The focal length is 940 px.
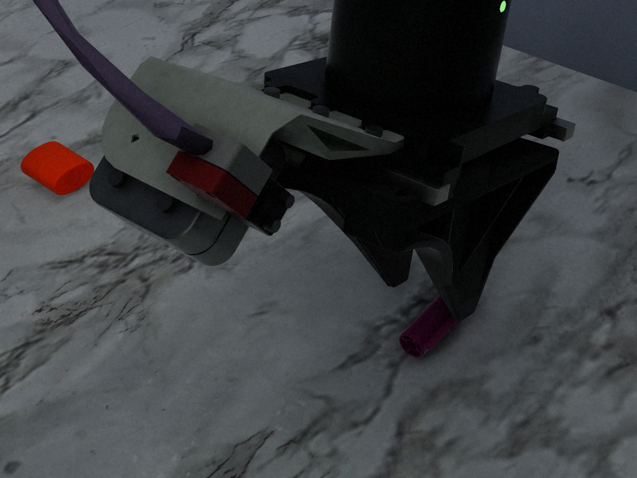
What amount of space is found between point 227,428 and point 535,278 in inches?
5.98

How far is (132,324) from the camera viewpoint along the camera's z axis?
1.365 feet

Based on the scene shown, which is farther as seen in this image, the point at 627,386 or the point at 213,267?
the point at 213,267

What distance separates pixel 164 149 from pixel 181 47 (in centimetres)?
36.2

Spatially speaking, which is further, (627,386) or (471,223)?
(627,386)

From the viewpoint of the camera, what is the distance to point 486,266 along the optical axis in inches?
14.57

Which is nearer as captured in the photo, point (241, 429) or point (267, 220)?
point (267, 220)

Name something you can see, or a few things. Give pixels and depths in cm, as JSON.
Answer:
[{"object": "magenta pen cap", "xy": [433, 332], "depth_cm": 38.3}]

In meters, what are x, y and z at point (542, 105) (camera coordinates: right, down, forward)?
(0.077, -0.046, 0.320)

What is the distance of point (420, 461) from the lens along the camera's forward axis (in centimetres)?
34.9

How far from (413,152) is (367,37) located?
0.130 ft

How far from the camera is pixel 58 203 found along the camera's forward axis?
0.488 metres

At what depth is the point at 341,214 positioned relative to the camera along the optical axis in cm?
34.9

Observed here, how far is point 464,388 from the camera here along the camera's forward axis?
37.3cm

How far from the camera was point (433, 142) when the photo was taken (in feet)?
0.894

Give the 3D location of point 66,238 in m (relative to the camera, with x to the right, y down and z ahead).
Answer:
(-0.125, 0.000, 0.465)

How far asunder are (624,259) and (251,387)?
17.7cm

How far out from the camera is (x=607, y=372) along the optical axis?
37.3 centimetres
